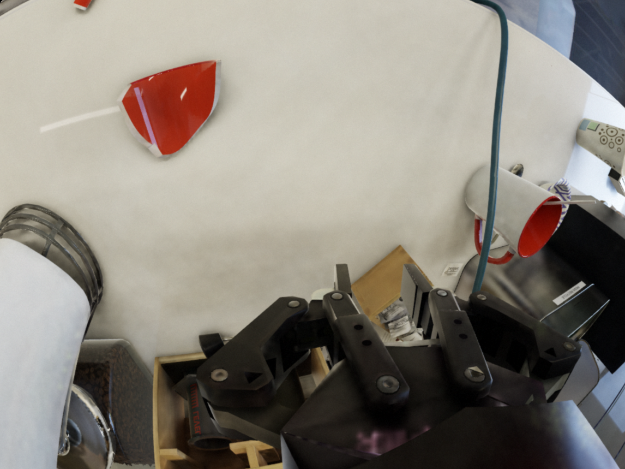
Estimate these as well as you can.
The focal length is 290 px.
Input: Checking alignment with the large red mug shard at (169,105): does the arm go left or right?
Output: left
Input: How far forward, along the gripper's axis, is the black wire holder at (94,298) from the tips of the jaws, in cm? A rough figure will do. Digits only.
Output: 6
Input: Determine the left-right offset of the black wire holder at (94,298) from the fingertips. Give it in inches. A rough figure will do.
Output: left by 12
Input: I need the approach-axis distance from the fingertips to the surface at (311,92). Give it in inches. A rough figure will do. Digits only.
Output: 4
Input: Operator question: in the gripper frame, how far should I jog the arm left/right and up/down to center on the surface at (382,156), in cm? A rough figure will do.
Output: right by 3, up by 7
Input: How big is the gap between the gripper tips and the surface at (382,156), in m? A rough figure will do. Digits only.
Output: 0.17
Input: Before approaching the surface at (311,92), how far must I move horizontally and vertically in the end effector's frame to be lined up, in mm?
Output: left by 41, up by 128
